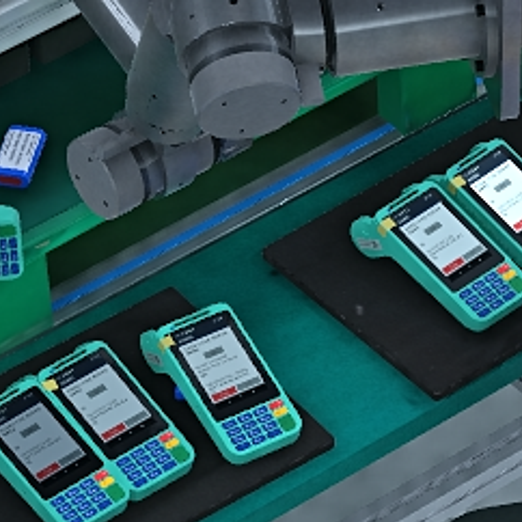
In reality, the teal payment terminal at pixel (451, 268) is 0.08 m wide.
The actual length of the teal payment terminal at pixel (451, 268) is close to 0.15 m.
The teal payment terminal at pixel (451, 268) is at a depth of 4.28 m.
